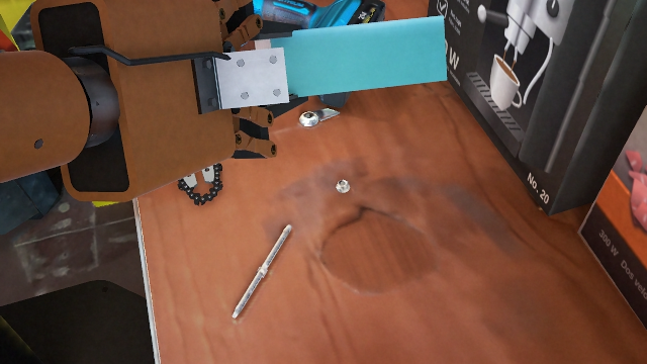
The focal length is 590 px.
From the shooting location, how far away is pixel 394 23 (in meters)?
0.413

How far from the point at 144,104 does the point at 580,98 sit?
0.327 m

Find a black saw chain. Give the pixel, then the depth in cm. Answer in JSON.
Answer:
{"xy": [190, 190], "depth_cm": 54.7}

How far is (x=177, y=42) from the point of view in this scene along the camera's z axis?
266 millimetres

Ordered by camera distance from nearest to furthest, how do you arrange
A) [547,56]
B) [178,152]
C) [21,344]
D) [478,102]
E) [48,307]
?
1. [178,152]
2. [547,56]
3. [478,102]
4. [21,344]
5. [48,307]

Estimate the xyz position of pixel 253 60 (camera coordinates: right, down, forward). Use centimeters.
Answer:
(-3.4, -6.0, 29.0)

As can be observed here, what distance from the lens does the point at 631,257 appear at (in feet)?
1.464

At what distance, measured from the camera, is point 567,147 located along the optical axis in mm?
466

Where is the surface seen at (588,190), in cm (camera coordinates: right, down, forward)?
(22.8, 0.7, 50.9)

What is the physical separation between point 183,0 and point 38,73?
0.093 m

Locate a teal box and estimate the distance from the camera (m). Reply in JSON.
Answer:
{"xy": [403, 38], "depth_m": 0.417}

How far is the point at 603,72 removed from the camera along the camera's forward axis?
16.02 inches

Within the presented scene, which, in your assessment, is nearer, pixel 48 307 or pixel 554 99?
pixel 554 99

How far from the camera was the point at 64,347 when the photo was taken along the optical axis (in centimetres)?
108.8

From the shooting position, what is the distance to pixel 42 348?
42.82 inches

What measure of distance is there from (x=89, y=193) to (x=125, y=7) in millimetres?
79

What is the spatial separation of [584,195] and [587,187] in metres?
0.011

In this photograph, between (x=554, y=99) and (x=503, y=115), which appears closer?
(x=554, y=99)

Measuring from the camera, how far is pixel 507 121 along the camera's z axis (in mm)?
542
